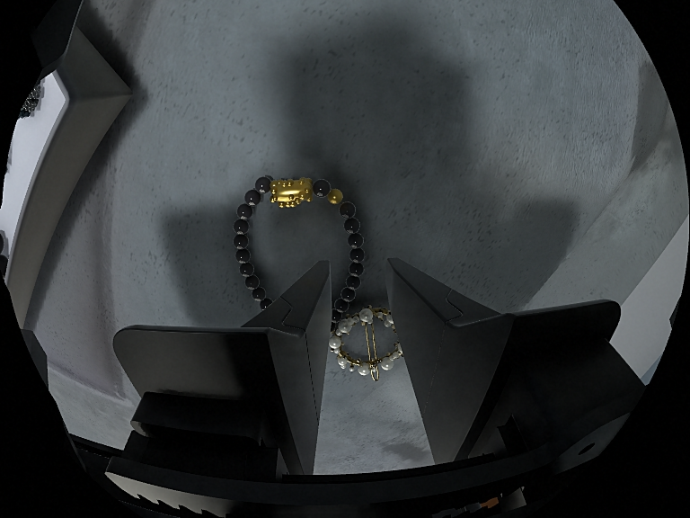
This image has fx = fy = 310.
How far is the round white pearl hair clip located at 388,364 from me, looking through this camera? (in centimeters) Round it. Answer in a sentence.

The distance between the camera and the round white pearl hair clip located at 388,364 comes out to 15 cm.

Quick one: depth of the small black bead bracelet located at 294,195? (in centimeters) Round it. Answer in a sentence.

The distance between the lens and the small black bead bracelet located at 294,195 is 11 cm.

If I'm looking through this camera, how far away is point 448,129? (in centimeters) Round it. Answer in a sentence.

The z-distance from the camera to point 448,129 is 11 cm.

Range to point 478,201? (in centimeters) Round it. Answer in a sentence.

Point 478,201 sits 12 cm from the camera.

